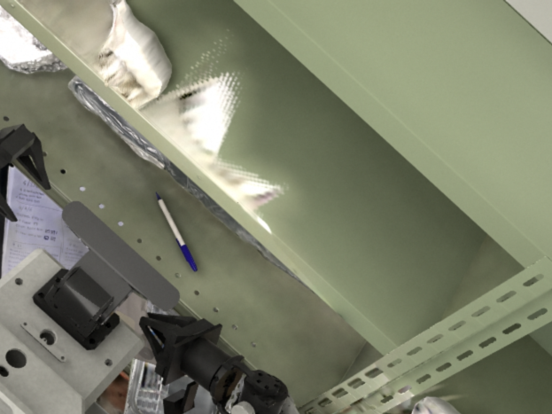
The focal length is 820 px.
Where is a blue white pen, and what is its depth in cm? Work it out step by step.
Pixel: (167, 214)
Edge pixels: (156, 194), (196, 271)
Apparent span = √((196 - 156)² + (271 - 194)²) = 87 px
True span ≈ 14.5 cm
Depth = focal length · true span / apparent span = 820 · 14.5 / 87 = 136.7 cm
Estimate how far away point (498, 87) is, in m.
0.978
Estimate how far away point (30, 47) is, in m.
1.288
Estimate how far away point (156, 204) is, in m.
1.313
